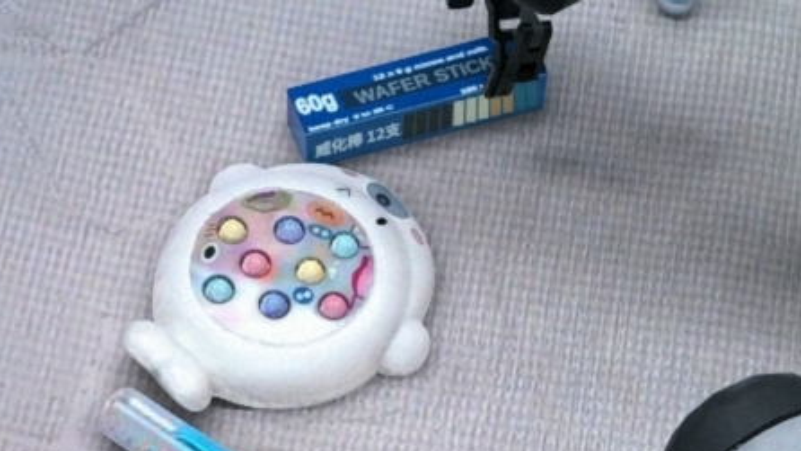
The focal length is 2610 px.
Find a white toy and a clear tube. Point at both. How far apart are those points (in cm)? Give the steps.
White toy: at (232, 311), depth ≈ 199.4 cm
Clear tube: at (132, 410), depth ≈ 195.7 cm
Offset across the image ≈ 10.5 cm
Depth offset = 199.4 - 195.7 = 3.7 cm
Total distance = √(offset across the image² + depth offset²) = √(10.5² + 3.7²) = 11.1 cm
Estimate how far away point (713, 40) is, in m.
2.185
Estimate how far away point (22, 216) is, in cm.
209.2
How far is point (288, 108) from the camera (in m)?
2.113
